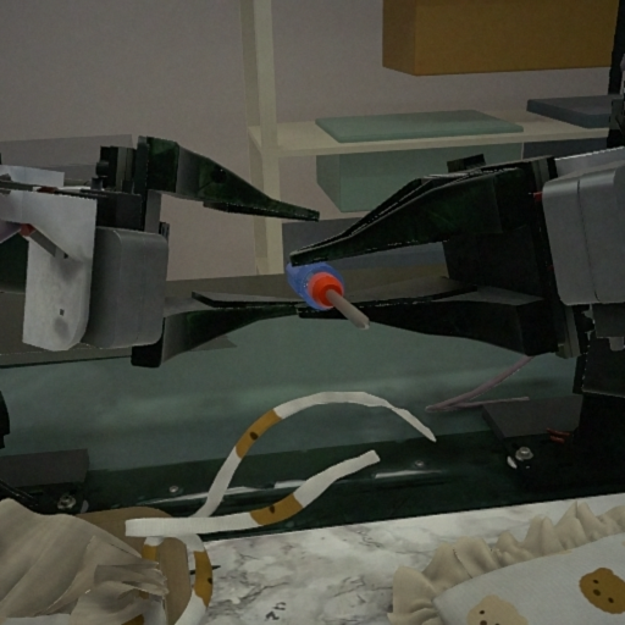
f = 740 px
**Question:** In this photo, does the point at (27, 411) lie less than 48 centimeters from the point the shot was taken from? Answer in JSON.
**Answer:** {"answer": false}

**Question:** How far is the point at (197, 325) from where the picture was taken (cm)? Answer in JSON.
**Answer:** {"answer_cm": 34.7}

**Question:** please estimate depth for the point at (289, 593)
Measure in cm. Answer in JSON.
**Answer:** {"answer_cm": 58.2}

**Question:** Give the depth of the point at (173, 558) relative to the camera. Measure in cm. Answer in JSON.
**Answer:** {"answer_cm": 45.4}

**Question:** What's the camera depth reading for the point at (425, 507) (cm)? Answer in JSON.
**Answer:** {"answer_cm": 67.5}

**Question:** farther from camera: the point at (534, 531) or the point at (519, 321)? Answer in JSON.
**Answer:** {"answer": "point at (534, 531)"}

